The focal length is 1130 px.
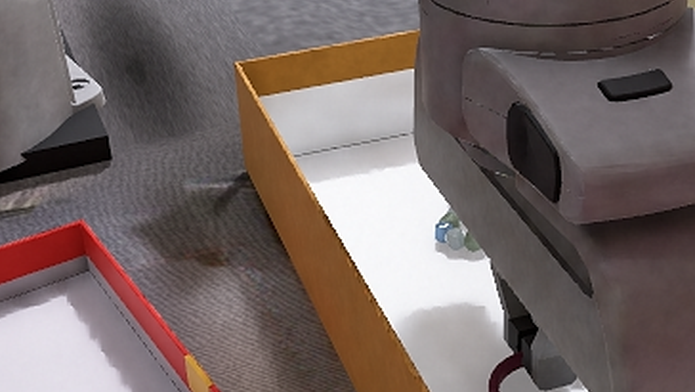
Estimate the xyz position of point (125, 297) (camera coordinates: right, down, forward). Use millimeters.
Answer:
(-100, 46, 508)

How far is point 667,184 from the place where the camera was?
0.33 meters

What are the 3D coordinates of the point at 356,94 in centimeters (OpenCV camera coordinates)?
(0.5, -5.7, 64.0)

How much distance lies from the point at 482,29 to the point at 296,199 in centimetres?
17.9

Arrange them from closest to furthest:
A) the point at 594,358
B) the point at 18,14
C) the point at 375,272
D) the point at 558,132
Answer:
the point at 558,132 < the point at 594,358 < the point at 375,272 < the point at 18,14

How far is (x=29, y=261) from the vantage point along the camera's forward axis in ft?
1.76

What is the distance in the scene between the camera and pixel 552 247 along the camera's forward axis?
0.39 metres

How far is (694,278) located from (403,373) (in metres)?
0.10

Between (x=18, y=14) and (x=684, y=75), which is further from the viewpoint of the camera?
(x=18, y=14)

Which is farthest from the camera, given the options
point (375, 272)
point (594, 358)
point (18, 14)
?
point (18, 14)

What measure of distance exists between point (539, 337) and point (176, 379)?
15.1cm

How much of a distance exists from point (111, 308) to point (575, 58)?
269mm

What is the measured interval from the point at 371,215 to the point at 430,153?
0.10m

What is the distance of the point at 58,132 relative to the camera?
653 mm

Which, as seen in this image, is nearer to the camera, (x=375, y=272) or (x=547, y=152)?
(x=547, y=152)

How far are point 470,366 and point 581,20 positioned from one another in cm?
18.4

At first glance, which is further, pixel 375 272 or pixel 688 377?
pixel 375 272

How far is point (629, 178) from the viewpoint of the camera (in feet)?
1.06

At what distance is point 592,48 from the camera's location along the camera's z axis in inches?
13.84

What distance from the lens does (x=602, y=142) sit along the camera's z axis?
0.33 m

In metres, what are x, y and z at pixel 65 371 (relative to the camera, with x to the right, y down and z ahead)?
(-0.123, 0.077, 0.488)

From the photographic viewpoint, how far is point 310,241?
50.4 centimetres

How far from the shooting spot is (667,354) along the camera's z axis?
345mm
